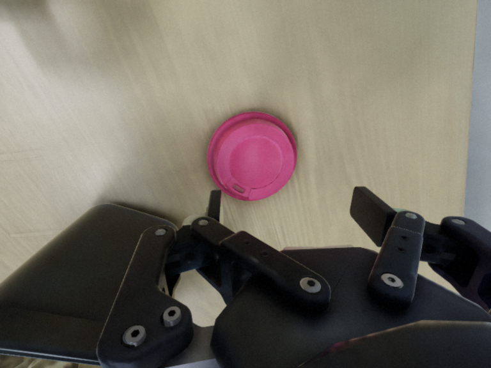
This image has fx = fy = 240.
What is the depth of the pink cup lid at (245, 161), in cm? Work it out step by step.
Actual size ≈ 9.4 cm
Opposite edges: (219, 188), (283, 124)
Size in the image = √((283 − 219)² + (188 − 124)²) = 91 px
Distance = focal length × actual size ÷ size in the image = 240 × 9.4 ÷ 91 = 24.8 cm
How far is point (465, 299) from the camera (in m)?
0.075
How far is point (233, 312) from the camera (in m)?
0.071
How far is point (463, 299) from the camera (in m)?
0.074
